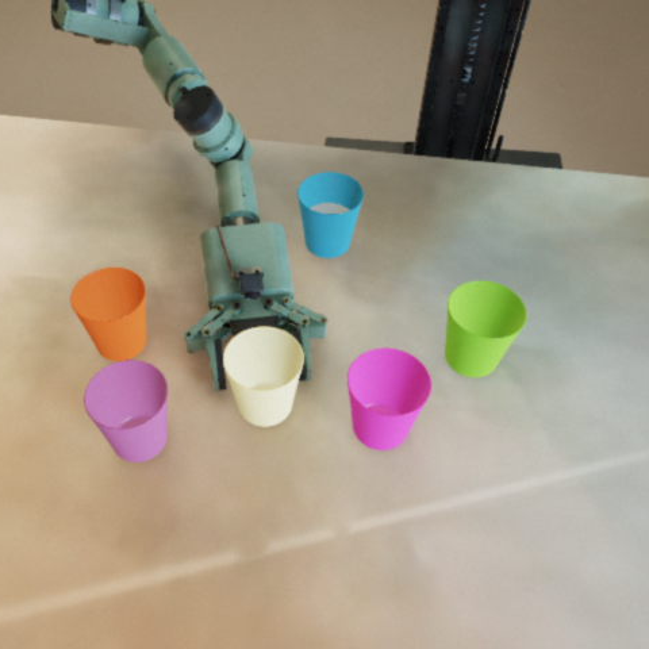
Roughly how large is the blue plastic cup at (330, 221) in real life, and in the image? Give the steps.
True span ≈ 10.5 cm
Edge pixels: (330, 172), (330, 258)
Apparent span = 258 - 172 = 86 px
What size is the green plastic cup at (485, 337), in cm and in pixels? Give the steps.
True span ≈ 10.0 cm
Edge pixels: (483, 375), (489, 281)
Apparent span = √((489 - 483)² + (375 - 281)²) = 94 px
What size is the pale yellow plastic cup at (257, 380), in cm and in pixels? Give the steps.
True span ≈ 9.8 cm
Edge pixels: (247, 420), (271, 327)
Apparent span = √((271 - 247)² + (420 - 327)²) = 96 px
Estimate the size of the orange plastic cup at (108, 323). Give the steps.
True span ≈ 10.0 cm
Edge pixels: (107, 267), (109, 359)
Apparent span = √((109 - 107)² + (359 - 267)²) = 92 px
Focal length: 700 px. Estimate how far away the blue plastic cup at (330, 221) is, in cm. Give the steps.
Depth = focal length × true span / apparent span = 700 × 10.5 / 86 = 85.5 cm
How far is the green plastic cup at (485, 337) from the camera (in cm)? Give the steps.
Depth = focal length × true span / apparent span = 700 × 10.0 / 94 = 74.5 cm
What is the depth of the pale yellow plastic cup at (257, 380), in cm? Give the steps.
Depth = focal length × true span / apparent span = 700 × 9.8 / 96 = 71.5 cm
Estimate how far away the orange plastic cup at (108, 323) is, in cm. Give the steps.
Depth = focal length × true span / apparent span = 700 × 10.0 / 92 = 76.1 cm
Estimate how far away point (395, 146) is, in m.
1.618
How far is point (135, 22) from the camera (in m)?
1.011
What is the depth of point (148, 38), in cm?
101.0
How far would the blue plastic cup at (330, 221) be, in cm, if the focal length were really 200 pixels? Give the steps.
Depth = focal length × true span / apparent span = 200 × 10.5 / 86 = 24.4 cm
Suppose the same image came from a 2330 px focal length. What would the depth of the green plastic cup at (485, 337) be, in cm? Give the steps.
Depth = focal length × true span / apparent span = 2330 × 10.0 / 94 = 247.9 cm
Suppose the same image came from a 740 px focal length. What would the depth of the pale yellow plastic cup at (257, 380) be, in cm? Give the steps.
Depth = focal length × true span / apparent span = 740 × 9.8 / 96 = 75.5 cm
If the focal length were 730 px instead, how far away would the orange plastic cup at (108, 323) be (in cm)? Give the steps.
Depth = focal length × true span / apparent span = 730 × 10.0 / 92 = 79.3 cm
